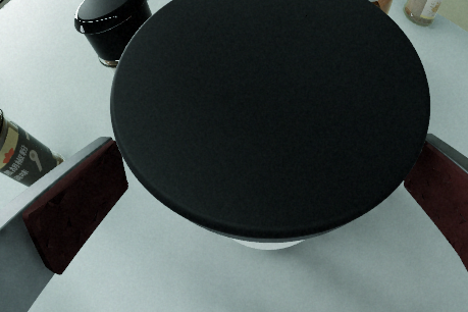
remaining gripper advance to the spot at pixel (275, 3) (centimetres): 1.6
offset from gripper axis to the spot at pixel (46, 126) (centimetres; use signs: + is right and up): -20.8, -3.4
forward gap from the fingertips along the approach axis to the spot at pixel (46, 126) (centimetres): 11.7
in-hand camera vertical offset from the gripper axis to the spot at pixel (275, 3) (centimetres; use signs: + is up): +4.5
